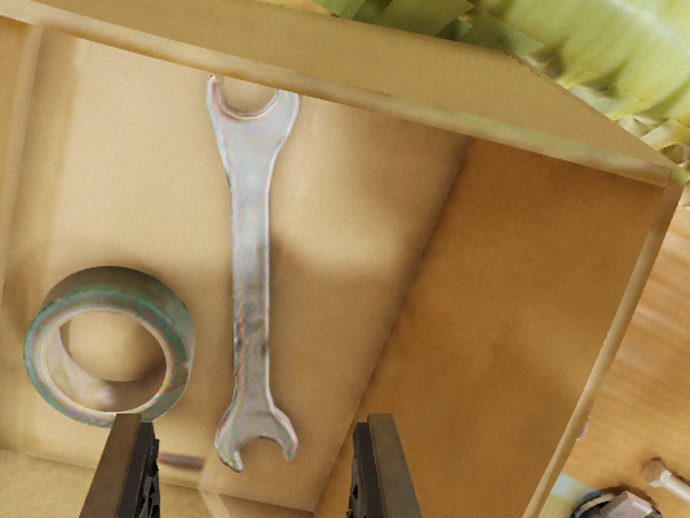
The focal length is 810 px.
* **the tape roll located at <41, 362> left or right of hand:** Left
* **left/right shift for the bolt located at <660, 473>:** 5.8 in right
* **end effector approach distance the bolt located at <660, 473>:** 5.2 in
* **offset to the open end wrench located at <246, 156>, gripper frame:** 0.2 in left, 0.6 in up, 4.5 in forward
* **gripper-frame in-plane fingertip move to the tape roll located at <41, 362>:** 2.7 in left, 1.9 in down
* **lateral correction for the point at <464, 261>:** 2.2 in right
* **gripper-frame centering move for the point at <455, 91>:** 1.5 in right, 2.1 in up
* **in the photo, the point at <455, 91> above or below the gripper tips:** Above
